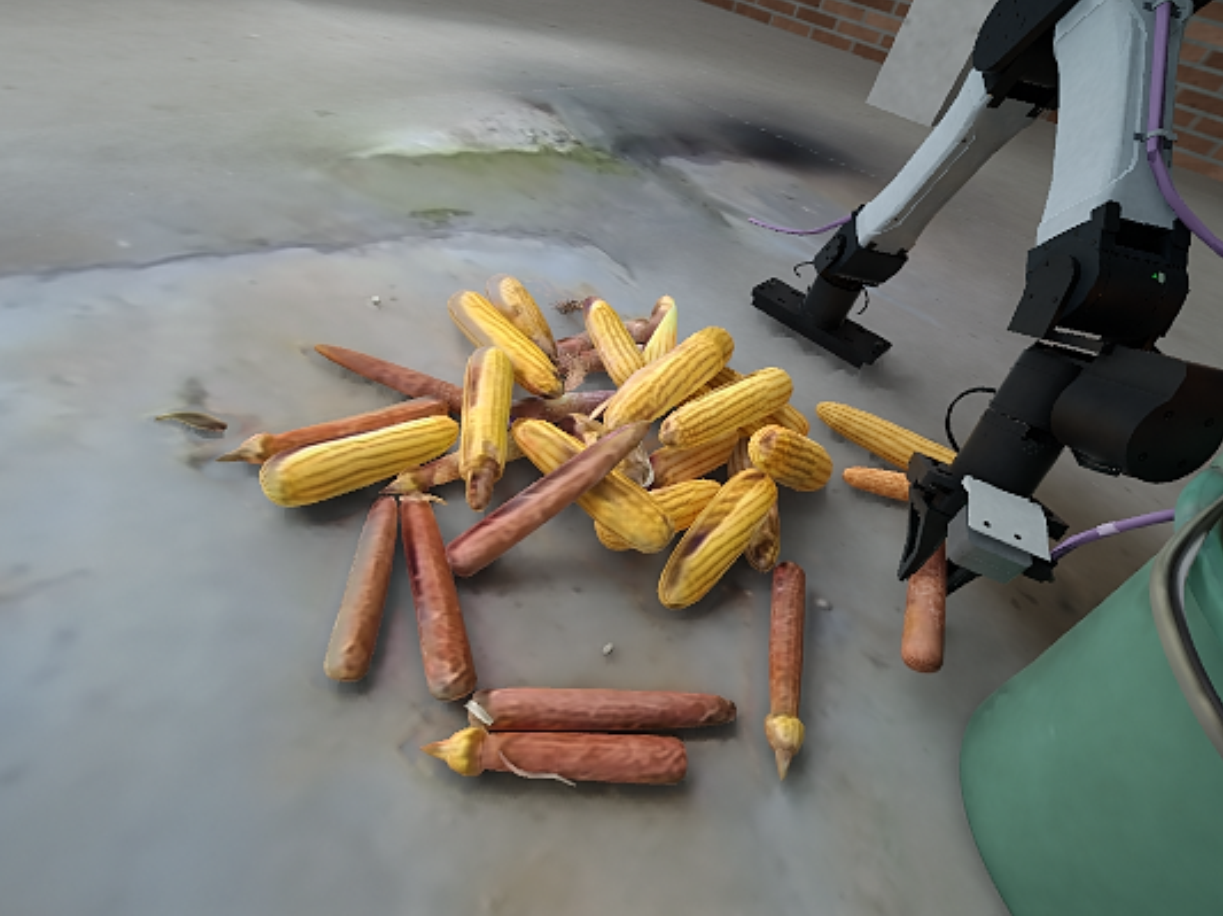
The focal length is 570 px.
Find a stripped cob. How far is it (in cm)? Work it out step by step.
Location: (503, 717)
Opposite edges: (468, 709), (736, 709)
Size in the image = 736 − 468 = 268 px
Real size ≈ 19.0 cm
Distance from the camera = focal length × real size ÷ size in the image = 570 × 19.0 ÷ 268 = 40.4 cm
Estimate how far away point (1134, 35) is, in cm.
38.3
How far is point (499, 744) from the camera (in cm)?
36.1
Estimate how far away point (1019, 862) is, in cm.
35.6
